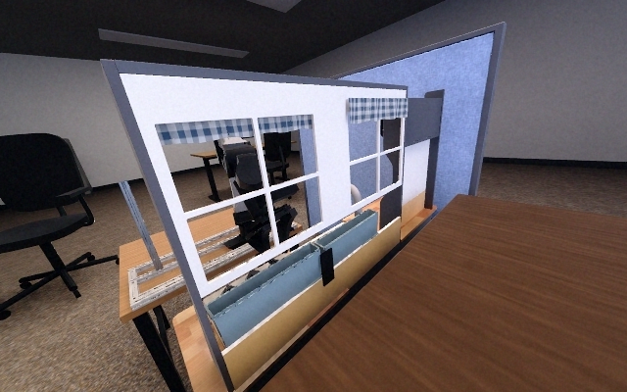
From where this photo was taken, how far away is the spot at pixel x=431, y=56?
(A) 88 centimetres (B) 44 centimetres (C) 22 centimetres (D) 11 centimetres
(A)
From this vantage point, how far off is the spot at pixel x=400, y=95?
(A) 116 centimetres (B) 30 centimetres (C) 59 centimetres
(C)
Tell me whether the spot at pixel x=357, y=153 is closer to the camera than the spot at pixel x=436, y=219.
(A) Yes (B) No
(B)
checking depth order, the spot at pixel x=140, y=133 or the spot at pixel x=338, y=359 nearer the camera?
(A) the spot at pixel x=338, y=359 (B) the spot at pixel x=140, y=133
(B)
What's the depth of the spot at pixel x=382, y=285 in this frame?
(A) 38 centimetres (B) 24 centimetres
(A)
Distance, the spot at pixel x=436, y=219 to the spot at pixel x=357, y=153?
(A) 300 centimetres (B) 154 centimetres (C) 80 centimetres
(C)
